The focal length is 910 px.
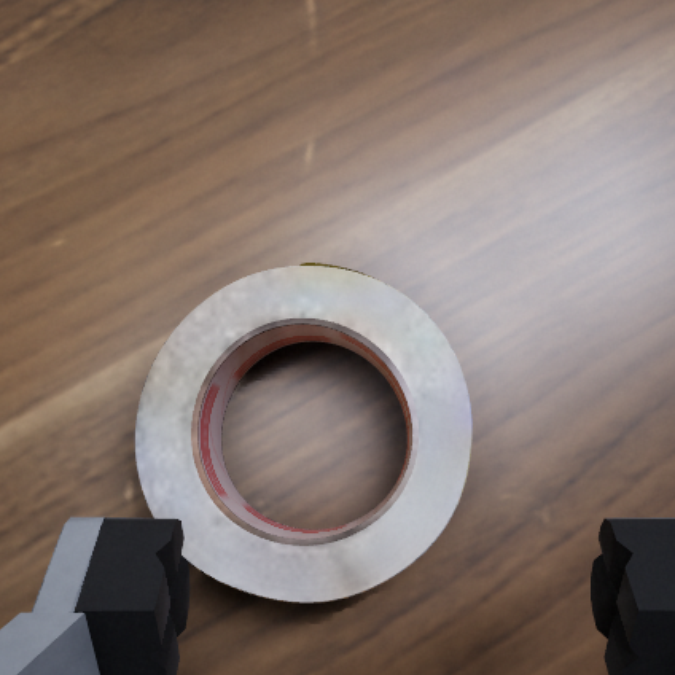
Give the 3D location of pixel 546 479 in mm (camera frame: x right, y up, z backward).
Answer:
(47, -32, -205)

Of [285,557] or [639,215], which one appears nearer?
[285,557]

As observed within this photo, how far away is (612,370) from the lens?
208 mm

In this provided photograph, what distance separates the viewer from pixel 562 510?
0.668ft

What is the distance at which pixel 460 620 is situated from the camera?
0.660 ft

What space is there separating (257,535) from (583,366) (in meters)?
0.084

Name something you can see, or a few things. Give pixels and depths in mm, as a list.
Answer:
- white roll (273,308): 183 mm

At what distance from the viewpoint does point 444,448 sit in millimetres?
178

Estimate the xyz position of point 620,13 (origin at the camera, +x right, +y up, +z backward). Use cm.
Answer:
(6.9, 7.9, -22.0)

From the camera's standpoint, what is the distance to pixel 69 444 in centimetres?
21.0

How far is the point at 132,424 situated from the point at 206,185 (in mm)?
58

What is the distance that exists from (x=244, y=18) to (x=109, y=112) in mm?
40

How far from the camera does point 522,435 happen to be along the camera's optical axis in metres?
0.206

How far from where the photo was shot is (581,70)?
0.218m

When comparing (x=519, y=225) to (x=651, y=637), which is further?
(x=519, y=225)

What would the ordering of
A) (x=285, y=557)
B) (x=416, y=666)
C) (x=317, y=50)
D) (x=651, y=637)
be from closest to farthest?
(x=651, y=637) < (x=285, y=557) < (x=416, y=666) < (x=317, y=50)

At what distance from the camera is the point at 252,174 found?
8.56 inches

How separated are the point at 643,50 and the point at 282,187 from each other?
0.093 m
